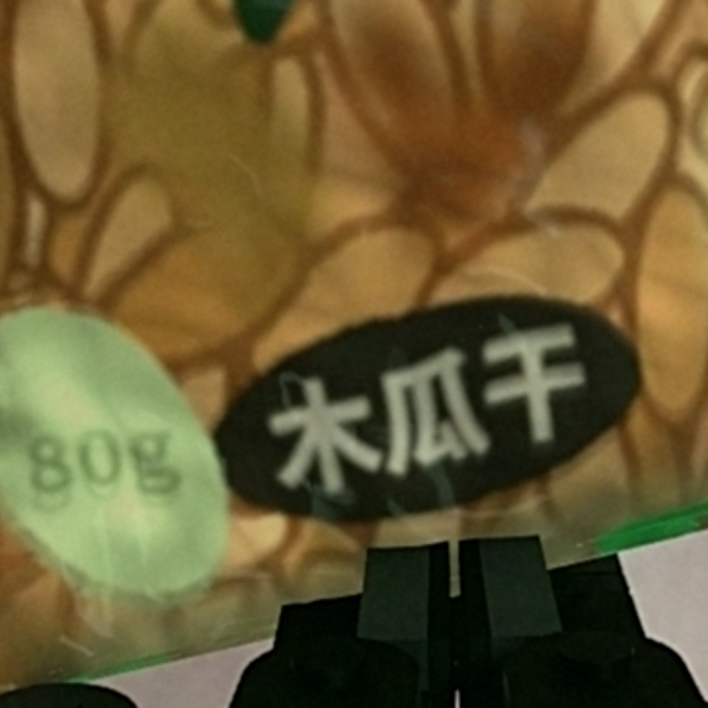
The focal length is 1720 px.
proximity winner pixel 252,699 vs pixel 336,515 = pixel 252,699
proximity winner pixel 112,699 vs pixel 164,498 = pixel 112,699
range to pixel 8,471 (mm) = 134
pixel 61,205 depth estimate (mm) = 129
pixel 246,127 depth (mm) = 126
estimated 3D distance, pixel 164,498 to pixel 8,471 (mm) = 12
